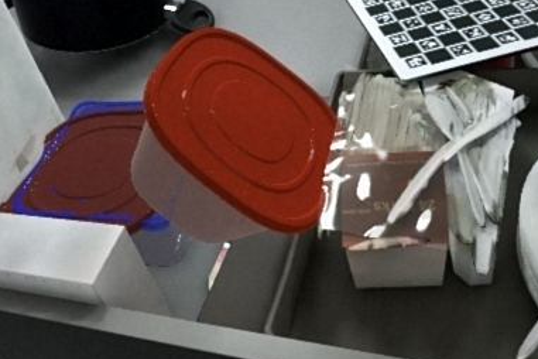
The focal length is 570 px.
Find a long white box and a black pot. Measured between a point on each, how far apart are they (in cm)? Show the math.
Long white box: pixel (37, 253), depth ~ 40.9 cm
Black pot: pixel (69, 3), depth ~ 76.3 cm
Difference across the image ~ 26.6 cm
Depth difference = 76.3 - 40.9 = 35.4 cm
Total distance = sqrt(difference across the image**2 + depth difference**2) = sqrt(26.6**2 + 35.4**2) = 44.3 cm
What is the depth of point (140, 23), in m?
0.814
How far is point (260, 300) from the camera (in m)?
0.424
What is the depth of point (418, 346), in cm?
36.7
